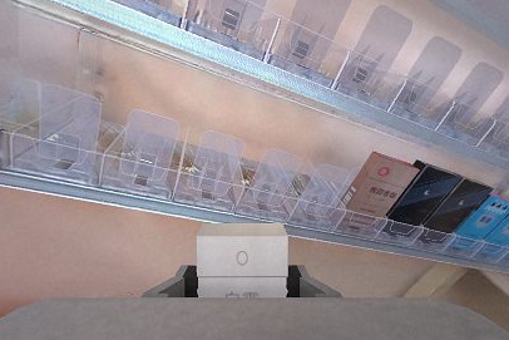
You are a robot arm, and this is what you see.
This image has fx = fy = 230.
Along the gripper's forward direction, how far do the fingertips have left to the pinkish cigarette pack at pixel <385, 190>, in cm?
Around 9.7 centimeters forward.

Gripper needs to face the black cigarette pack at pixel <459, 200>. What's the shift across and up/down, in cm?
Jog 26.0 centimeters right and 2.2 centimeters up.

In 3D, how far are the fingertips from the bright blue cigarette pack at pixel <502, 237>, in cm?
The gap is 40.8 centimeters.

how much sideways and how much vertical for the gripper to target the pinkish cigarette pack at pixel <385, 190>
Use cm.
15.5 centimeters right and 3.9 centimeters up, then it's aligned.

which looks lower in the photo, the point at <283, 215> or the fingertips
The fingertips are lower in the photo.

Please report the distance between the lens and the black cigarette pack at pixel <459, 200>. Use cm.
About 28.1 centimeters.

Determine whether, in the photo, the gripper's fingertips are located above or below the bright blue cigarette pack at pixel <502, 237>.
In the photo, the gripper's fingertips are below the bright blue cigarette pack at pixel <502, 237>.

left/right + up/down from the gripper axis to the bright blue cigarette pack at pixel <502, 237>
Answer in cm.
In gripper coordinates, pointing the fingers straight at the bright blue cigarette pack at pixel <502, 237> calls for a shift of 36.7 centimeters right and 4.4 centimeters down.

